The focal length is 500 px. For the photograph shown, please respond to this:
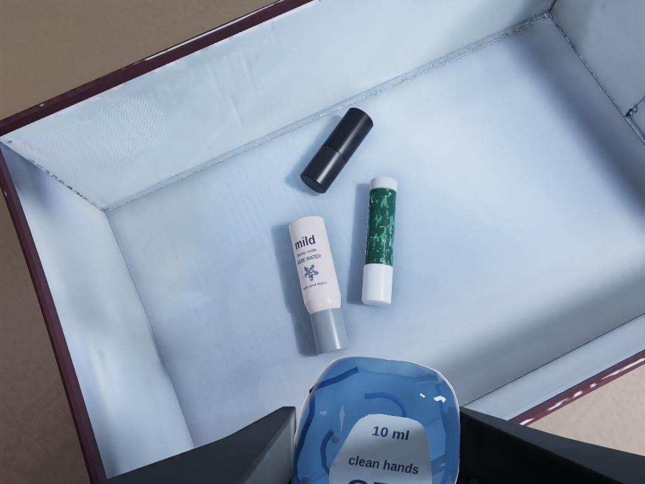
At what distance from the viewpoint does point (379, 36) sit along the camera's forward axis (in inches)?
10.20

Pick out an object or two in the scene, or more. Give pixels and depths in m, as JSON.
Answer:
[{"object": "pink lotion tube", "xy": [311, 244], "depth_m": 0.263}, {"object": "black lipstick tube", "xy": [327, 172], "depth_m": 0.278}]

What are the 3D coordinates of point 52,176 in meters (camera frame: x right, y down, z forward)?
(-0.131, -0.032, 0.243)

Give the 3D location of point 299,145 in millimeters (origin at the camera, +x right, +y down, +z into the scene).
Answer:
(-14, -58, 301)

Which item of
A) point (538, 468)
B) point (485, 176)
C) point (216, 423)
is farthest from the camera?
point (485, 176)

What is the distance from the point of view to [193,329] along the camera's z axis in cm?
27.3

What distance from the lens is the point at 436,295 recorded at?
0.895 ft

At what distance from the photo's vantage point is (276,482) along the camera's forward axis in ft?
0.216

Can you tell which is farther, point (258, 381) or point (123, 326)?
point (258, 381)

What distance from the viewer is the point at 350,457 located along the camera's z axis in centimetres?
8.5

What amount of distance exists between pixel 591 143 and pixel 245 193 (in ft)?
0.673

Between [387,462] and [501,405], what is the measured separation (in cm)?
13.3

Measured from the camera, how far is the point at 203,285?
0.280 metres

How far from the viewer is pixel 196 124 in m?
0.256

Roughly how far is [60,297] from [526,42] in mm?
298

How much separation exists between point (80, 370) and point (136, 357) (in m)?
0.055

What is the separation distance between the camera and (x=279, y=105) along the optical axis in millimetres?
274

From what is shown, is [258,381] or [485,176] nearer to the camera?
[258,381]
